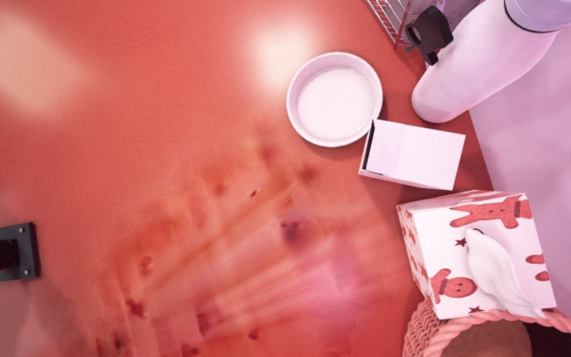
Query: Where along the depth axis is the round dish at pixel (344, 86), counting from the camera?
Result: Estimated at 43.8 cm.
Query: The white bottle at pixel (481, 53) or the white carton at pixel (397, 145), farther from camera?
Result: It's the white carton.
Query: Camera-to-spot at (312, 25) range?
Result: It's roughly 45.6 cm from the lens.
